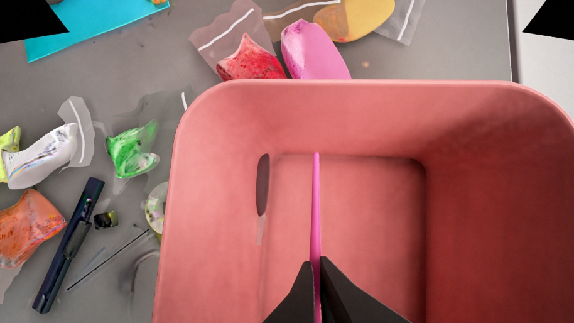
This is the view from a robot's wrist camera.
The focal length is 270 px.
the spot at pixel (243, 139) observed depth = 151 millimetres
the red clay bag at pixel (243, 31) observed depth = 214 millimetres
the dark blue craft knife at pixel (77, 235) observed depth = 220 millimetres
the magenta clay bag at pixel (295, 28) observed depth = 194 millimetres
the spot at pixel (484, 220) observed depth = 123 millimetres
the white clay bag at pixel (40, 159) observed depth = 213 millimetres
